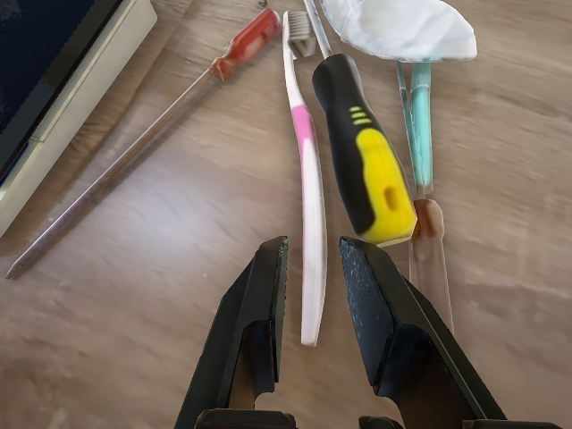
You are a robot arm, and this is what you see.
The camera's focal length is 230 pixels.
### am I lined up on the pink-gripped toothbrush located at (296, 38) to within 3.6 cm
No

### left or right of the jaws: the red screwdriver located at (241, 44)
Left

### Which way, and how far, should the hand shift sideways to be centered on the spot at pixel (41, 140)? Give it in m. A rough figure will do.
Left by 0.14 m

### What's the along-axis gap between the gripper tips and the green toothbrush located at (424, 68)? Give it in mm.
63 mm

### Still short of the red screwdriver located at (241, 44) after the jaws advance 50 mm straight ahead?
Yes

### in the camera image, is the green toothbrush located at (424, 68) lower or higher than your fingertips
Higher

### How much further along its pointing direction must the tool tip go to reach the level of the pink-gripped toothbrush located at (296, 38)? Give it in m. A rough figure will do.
0.08 m

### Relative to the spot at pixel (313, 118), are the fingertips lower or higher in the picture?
Lower

